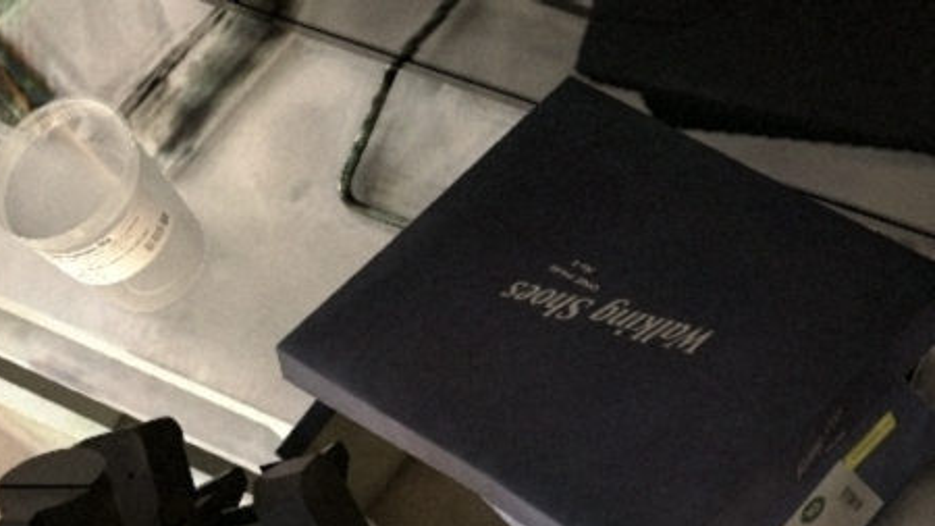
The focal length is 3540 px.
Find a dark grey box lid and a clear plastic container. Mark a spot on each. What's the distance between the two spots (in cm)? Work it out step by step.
Dark grey box lid: at (717, 398), depth ≈ 206.1 cm
Clear plastic container: at (73, 161), depth ≈ 249.0 cm
Gap across the image ≈ 43.1 cm
Depth gap = 249.0 - 206.1 = 42.9 cm
Distance = √(gap across the image² + depth gap²) = √(43.1² + 42.9²) = 60.8 cm
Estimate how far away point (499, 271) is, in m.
2.162
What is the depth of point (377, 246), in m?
2.434
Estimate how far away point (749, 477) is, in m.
2.019
